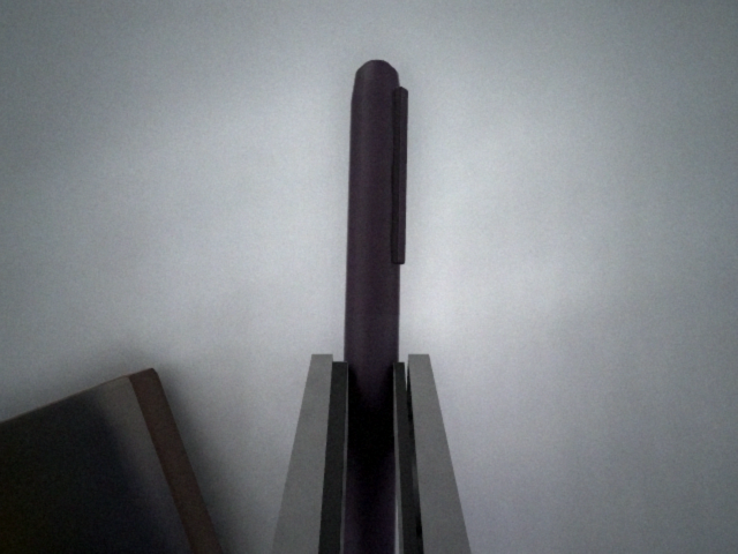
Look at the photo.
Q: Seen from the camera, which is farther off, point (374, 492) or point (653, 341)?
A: point (653, 341)
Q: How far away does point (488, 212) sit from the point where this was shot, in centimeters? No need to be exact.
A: 17
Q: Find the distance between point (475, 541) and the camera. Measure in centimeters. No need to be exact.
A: 17
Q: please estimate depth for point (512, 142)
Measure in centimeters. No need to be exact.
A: 18
